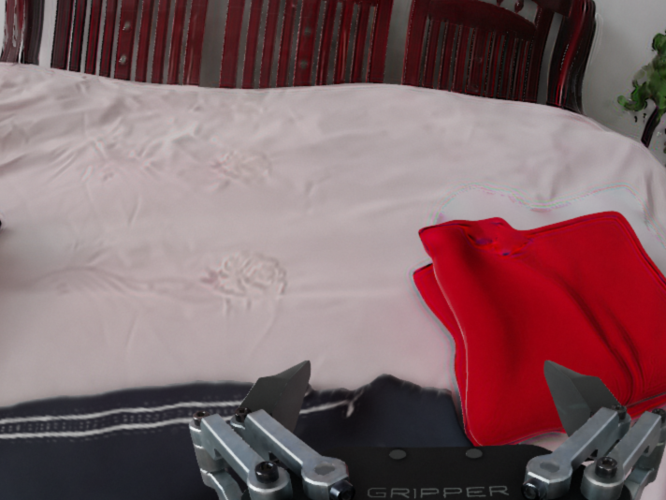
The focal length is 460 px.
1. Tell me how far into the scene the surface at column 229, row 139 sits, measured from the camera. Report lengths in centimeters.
Depth: 88 cm.
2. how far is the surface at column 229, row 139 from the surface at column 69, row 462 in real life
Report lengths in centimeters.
Estimated: 67 cm.
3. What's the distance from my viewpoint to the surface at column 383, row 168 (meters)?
About 0.85 m from the camera.
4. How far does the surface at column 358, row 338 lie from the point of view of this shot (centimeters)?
Somewhere near 51 cm.
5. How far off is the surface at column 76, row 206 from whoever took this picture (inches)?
I'd say 26 in.
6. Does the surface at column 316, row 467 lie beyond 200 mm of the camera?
Nope
